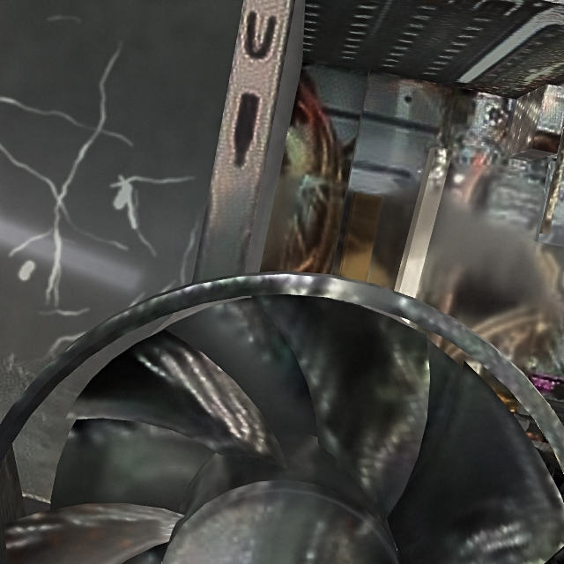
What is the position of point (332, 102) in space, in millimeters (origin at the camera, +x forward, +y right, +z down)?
(356, 27, -94)

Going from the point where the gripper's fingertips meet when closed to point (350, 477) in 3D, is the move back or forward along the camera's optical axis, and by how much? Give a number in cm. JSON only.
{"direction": "back", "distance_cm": 4.8}

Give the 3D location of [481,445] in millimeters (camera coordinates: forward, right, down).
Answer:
(115, 34, 28)

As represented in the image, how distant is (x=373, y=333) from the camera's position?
4.19 inches

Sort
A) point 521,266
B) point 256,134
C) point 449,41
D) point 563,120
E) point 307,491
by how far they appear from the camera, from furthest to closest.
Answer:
point 521,266 → point 563,120 → point 449,41 → point 256,134 → point 307,491

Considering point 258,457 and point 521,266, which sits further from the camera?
point 521,266

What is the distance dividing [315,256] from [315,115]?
74mm

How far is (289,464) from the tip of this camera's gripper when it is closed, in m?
0.053

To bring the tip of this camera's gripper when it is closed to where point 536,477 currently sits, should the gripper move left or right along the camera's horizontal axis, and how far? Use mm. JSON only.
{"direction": "right", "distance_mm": 42}

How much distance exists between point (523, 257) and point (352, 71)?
5.20 inches

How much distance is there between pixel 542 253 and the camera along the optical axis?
1.167ft

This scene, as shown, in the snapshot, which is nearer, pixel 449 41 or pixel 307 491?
pixel 307 491

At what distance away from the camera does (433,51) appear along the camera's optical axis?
0.968ft

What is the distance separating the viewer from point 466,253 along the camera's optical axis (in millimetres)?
355

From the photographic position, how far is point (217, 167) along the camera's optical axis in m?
0.189

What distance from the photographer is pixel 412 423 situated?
4.09 inches

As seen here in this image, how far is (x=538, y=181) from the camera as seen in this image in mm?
352

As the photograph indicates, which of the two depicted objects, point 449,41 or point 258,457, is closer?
point 258,457

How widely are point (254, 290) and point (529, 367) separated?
0.301 metres

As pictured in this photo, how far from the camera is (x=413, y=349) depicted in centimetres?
10.3

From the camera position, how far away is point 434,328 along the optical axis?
97 millimetres

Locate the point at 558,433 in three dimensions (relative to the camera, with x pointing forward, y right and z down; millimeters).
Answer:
(98, 40, 22)

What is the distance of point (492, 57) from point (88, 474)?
0.800ft

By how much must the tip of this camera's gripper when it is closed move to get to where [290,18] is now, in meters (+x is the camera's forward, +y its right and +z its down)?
(0.028, 0.003, -0.103)

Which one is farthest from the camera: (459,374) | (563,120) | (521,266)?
(521,266)

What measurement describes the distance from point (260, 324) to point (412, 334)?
31 millimetres

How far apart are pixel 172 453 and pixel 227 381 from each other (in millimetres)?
30
